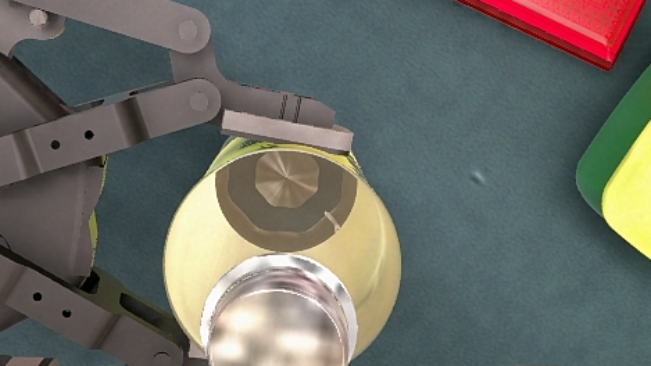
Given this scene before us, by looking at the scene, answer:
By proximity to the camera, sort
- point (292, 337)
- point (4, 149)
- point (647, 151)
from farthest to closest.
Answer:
point (647, 151)
point (4, 149)
point (292, 337)

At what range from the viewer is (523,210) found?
39.3cm

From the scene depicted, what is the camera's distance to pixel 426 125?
385 millimetres

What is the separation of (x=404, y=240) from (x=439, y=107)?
0.06 meters

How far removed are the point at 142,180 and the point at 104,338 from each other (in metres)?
0.14

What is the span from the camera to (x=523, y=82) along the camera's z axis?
1.259 feet

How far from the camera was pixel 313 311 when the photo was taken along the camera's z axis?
0.17m

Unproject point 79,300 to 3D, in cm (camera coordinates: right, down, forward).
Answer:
(-6.6, 3.2, 24.2)

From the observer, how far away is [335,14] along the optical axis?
1.232 ft

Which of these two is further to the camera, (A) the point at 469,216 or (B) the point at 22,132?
(A) the point at 469,216

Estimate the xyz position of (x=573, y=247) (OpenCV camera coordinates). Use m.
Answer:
(0.108, 0.028, 0.397)

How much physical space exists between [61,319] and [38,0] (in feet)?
0.28

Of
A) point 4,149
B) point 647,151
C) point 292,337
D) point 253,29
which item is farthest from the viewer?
point 253,29

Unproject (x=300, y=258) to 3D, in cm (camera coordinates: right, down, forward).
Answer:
(-0.5, 1.5, 18.2)

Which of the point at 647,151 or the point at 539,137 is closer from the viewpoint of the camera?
the point at 647,151

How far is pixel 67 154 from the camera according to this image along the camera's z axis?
0.770 feet

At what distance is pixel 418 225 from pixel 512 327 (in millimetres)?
63

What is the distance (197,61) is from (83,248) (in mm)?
60

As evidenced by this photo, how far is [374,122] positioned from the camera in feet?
1.26

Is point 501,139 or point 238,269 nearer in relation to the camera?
point 238,269

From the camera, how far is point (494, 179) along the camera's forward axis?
390 mm

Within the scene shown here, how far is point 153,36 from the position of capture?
9.38 inches
